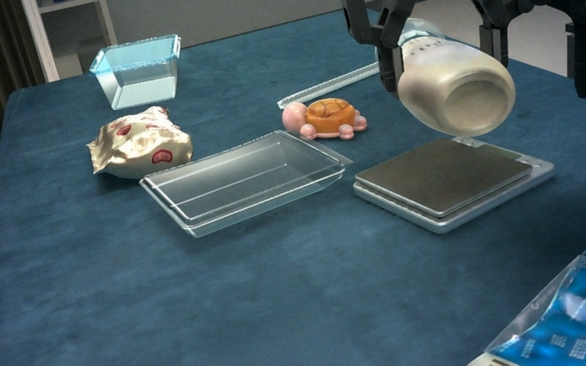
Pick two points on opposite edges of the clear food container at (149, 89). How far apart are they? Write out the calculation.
Real span ≈ 9.3 cm
Opposite edges: (105, 93), (176, 79)
Span in pixels = √((176 - 105)² + (93 - 79)²) = 72 px
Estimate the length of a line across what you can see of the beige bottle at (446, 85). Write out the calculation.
Real span ≈ 7.7 cm
Opposite edges: (403, 71), (512, 108)
Span in pixels = √((512 - 403)² + (108 - 71)²) = 115 px
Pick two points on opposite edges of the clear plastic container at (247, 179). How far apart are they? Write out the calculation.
Real span ≈ 15.1 cm
Opposite edges: (164, 209), (334, 150)
Span in pixels = √((334 - 164)² + (209 - 150)²) = 180 px
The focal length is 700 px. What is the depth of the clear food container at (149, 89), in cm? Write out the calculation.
Depth = focal length · real span / span in pixels = 700 · 9.3 / 72 = 90.4 cm
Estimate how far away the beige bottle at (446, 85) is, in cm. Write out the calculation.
Depth = focal length · real span / span in pixels = 700 · 7.7 / 115 = 46.9 cm
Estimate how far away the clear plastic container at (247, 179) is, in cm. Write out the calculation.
Depth = focal length · real span / span in pixels = 700 · 15.1 / 180 = 58.7 cm
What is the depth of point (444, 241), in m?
0.484
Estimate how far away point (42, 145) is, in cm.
82.0
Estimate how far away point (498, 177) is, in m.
0.517
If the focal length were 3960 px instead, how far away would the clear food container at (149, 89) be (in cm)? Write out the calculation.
Depth = focal length · real span / span in pixels = 3960 · 9.3 / 72 = 511.5 cm
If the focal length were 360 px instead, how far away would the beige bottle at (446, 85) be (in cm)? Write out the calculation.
Depth = focal length · real span / span in pixels = 360 · 7.7 / 115 = 24.1 cm
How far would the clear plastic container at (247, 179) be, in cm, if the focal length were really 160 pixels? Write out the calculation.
Depth = focal length · real span / span in pixels = 160 · 15.1 / 180 = 13.4 cm
